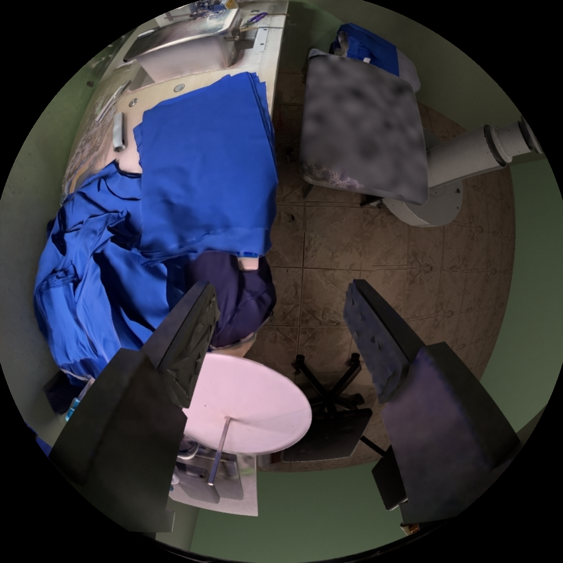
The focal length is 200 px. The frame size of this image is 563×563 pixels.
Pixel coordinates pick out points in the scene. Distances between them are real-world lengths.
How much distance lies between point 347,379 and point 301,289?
2.085ft

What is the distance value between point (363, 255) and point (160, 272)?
1073 mm

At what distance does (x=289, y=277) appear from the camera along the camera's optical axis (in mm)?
1103

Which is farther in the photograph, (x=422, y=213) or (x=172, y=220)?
(x=422, y=213)

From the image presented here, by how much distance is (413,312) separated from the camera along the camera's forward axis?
116.6 cm

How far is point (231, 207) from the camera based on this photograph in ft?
0.896

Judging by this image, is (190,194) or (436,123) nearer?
(190,194)

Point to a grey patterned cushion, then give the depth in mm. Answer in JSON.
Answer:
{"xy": [350, 123], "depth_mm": 428}

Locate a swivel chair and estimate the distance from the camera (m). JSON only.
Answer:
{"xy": [335, 441], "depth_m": 0.789}

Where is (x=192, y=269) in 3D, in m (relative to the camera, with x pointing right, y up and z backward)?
(-0.129, 0.018, -0.272)

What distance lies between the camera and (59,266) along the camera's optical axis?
24.6cm

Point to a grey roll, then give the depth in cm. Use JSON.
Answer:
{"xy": [121, 125], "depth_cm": 22.6}

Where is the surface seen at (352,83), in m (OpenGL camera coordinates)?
(0.224, 0.622, -0.385)

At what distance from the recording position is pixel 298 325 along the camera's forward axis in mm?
1156

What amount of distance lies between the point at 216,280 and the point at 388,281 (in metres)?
1.125

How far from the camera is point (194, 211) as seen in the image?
26.6cm

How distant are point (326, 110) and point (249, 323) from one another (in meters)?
0.590

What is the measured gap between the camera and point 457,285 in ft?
3.750

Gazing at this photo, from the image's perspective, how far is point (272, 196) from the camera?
279 mm

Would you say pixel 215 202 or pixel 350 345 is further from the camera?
pixel 350 345
